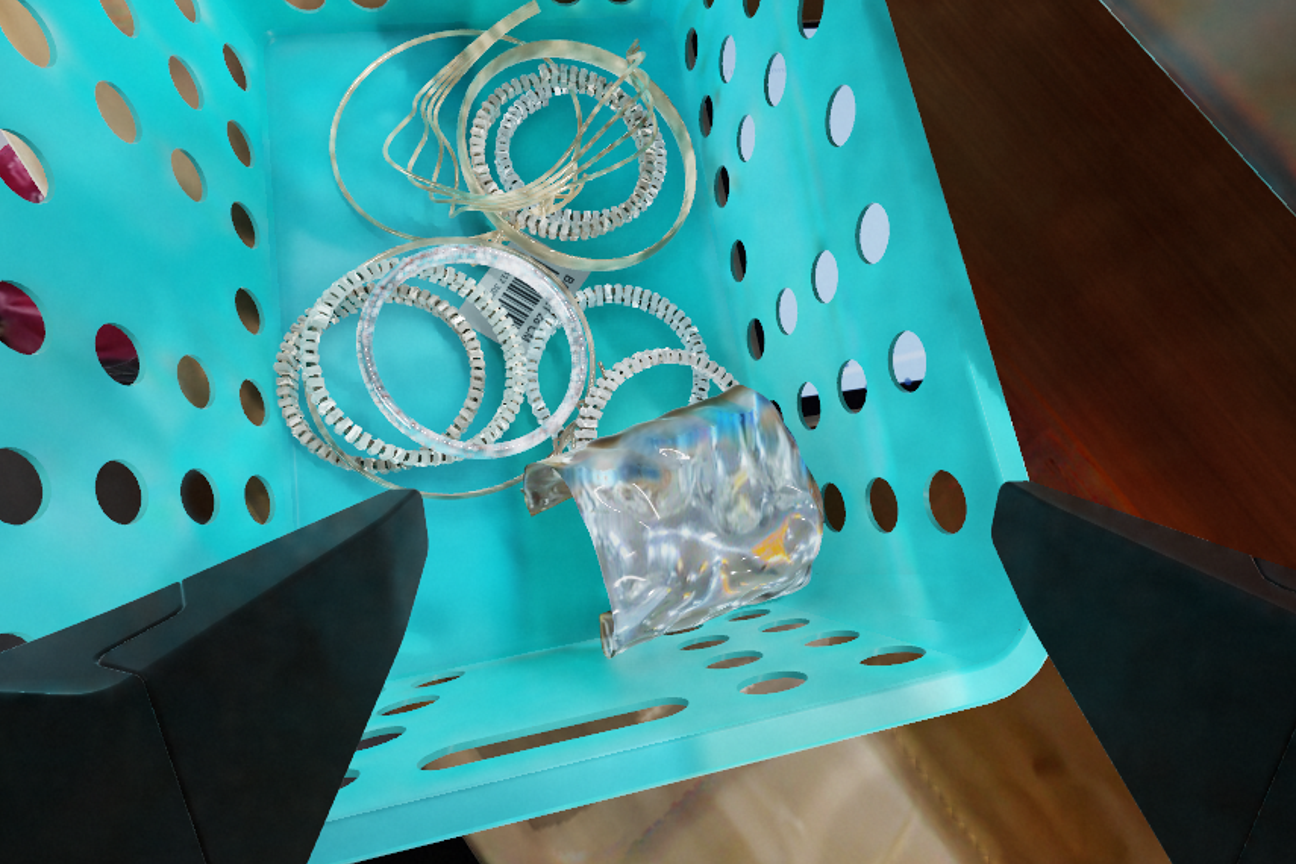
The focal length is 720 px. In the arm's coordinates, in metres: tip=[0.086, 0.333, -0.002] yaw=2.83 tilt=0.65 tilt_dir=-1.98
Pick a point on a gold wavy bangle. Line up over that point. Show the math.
Gold wavy bangle: at (484, 43)
Where the gripper would land: (667, 563)
Error right in the picture ~ -0.063 m
Error up in the picture ~ 0.200 m
Picture right, in the arm's axes = (cos(yaw), sin(yaw)) = (cos(2.83), sin(2.83)) = (-0.952, 0.307)
Picture up, in the arm's axes = (-sin(yaw), cos(yaw)) = (-0.307, -0.952)
Move = error right * picture right + error up * picture up = -0.063 * (-0.952, 0.307) + 0.200 * (-0.307, -0.952) = (-0.001, -0.210) m
Target = tip + move = (0.086, 0.333) + (-0.001, -0.210) = (0.085, 0.123) m
Length of the move = sqrt((-0.001)**2 + (-0.210)**2) = 0.210 m
Lined up before moving (within 0.02 m)? 0.210 >= 0.02, so no
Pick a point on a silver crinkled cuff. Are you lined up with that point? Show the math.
Silver crinkled cuff: at (738, 490)
Where the gripper would land: (667, 563)
Error right in the picture ~ 0.021 m
Error up in the picture ~ 0.020 m
Picture right, in the arm's axes = (cos(yaw), sin(yaw)) = (cos(2.83), sin(2.83)) = (-0.952, 0.307)
Picture up, in the arm's axes = (-sin(yaw), cos(yaw)) = (-0.307, -0.952)
Move = error right * picture right + error up * picture up = 0.021 * (-0.952, 0.307) + 0.020 * (-0.307, -0.952) = (-0.026, -0.013) m
Target = tip + move = (0.086, 0.333) + (-0.026, -0.013) = (0.060, 0.320) m
Length of the move = sqrt((-0.026)**2 + (-0.013)**2) = 0.029 m
Lined up (within 0.02 m)? 0.029 >= 0.02, so no
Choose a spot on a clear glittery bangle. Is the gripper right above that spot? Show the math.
Clear glittery bangle: at (376, 387)
Where the gripper would land: (667, 563)
Error right in the picture ~ -0.081 m
Error up in the picture ~ 0.052 m
Picture right, in the arm's axes = (cos(yaw), sin(yaw)) = (cos(2.83), sin(2.83)) = (-0.952, 0.307)
Picture up, in the arm's axes = (-sin(yaw), cos(yaw)) = (-0.307, -0.952)
Move = error right * picture right + error up * picture up = -0.081 * (-0.952, 0.307) + 0.052 * (-0.307, -0.952) = (0.061, -0.074) m
Target = tip + move = (0.086, 0.333) + (0.061, -0.074) = (0.147, 0.259) m
Length of the move = sqrt(0.061**2 + (-0.074)**2) = 0.096 m
Lined up (within 0.02 m)? 0.096 >= 0.02, so no
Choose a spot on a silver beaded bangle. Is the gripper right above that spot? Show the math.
Silver beaded bangle: at (373, 447)
Where the gripper would land: (667, 563)
Error right in the picture ~ -0.083 m
Error up in the picture ~ 0.037 m
Picture right, in the arm's axes = (cos(yaw), sin(yaw)) = (cos(2.83), sin(2.83)) = (-0.952, 0.307)
Picture up, in the arm's axes = (-sin(yaw), cos(yaw)) = (-0.307, -0.952)
Move = error right * picture right + error up * picture up = -0.083 * (-0.952, 0.307) + 0.037 * (-0.307, -0.952) = (0.068, -0.061) m
Target = tip + move = (0.086, 0.333) + (0.068, -0.061) = (0.154, 0.272) m
Length of the move = sqrt(0.068**2 + (-0.061)**2) = 0.091 m
Lined up (within 0.02 m)? 0.091 >= 0.02, so no
